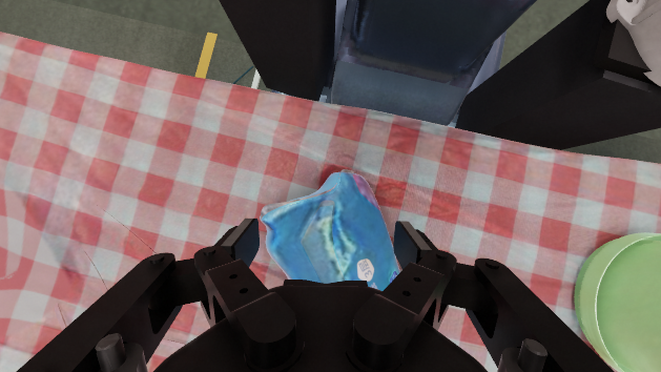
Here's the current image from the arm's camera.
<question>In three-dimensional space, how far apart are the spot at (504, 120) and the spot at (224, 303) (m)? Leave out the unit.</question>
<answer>0.515</answer>
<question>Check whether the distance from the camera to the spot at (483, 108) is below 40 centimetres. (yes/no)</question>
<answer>No.</answer>
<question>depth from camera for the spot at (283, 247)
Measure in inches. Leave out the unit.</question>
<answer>8.4</answer>
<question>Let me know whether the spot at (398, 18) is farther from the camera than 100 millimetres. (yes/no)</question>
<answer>Yes.</answer>
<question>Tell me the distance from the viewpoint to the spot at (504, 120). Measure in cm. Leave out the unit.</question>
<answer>42.1</answer>
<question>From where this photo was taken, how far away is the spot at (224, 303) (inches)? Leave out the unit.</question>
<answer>2.7</answer>
